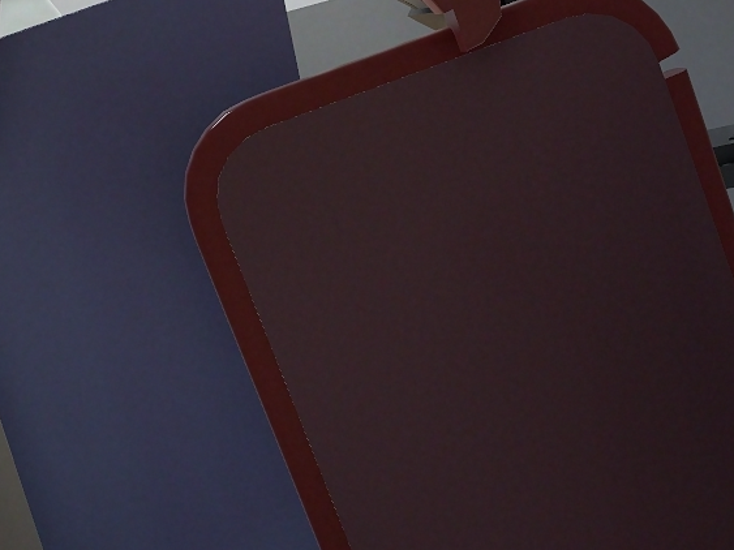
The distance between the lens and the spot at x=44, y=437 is 43.4 centimetres.
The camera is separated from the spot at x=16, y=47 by 41.7 centimetres.
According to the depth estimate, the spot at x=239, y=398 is 45.8 centimetres from the camera.
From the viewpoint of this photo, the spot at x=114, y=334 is 43.8 centimetres away.
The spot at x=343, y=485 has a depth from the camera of 40.9 centimetres.
